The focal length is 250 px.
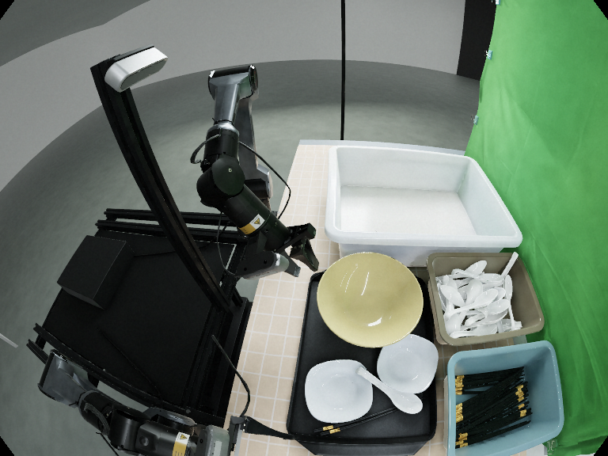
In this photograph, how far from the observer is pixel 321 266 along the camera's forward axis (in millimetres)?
640

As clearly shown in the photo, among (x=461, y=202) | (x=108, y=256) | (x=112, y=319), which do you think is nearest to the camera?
(x=112, y=319)

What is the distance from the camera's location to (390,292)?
537 mm

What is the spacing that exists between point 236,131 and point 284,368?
1.509ft

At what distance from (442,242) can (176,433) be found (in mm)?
586

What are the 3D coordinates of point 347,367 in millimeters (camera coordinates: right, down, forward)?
(86, 272, 439)

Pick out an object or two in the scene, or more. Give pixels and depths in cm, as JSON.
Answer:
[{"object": "blue box", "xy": [462, 362], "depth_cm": 37.1}, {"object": "white bowl", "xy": [327, 385], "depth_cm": 42.9}, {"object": "brown box", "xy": [521, 279], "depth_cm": 47.0}, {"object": "white spoon", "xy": [492, 276], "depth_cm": 51.5}, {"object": "black box", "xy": [95, 266], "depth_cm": 62.7}, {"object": "large yellow bowl", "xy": [387, 295], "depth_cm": 53.9}]

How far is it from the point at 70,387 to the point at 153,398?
232 millimetres

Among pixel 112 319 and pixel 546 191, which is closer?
pixel 546 191

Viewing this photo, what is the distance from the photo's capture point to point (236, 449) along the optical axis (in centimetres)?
24.2

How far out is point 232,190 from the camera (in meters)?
0.35

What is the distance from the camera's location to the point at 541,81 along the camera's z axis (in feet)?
1.14

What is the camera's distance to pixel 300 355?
473 millimetres

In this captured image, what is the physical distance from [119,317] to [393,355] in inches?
29.14

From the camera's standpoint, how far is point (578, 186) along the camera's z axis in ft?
0.98

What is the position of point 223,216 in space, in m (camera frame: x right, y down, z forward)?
(-0.269, -0.038, 0.820)

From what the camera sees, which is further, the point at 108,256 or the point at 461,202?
the point at 461,202

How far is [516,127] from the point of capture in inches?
19.47
